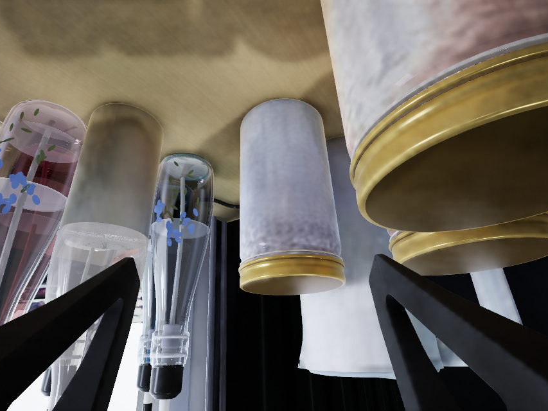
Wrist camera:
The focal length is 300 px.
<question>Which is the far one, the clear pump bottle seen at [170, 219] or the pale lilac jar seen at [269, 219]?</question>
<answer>My answer is the clear pump bottle.</answer>
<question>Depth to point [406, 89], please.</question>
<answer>Somewhere near 3.7 inches.</answer>
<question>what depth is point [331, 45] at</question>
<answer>Its depth is about 5.7 inches.</answer>
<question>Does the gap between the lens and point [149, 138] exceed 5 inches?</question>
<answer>yes</answer>
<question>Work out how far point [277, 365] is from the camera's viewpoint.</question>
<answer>It's 25.9 inches away.</answer>
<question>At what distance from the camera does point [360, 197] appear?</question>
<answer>Maybe 4.3 inches.</answer>
